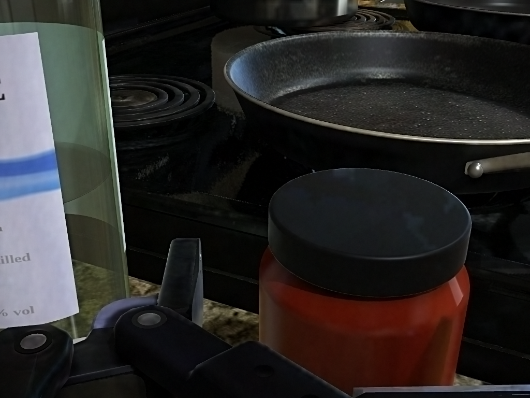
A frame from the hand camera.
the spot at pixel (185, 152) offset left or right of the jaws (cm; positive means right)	-7.1
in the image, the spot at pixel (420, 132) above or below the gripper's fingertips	above
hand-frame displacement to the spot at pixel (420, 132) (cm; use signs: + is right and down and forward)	(9.6, 3.9, 27.4)
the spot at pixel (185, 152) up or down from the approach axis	down
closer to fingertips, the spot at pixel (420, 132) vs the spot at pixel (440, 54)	spot at pixel (420, 132)
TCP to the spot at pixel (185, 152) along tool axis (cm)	28.2
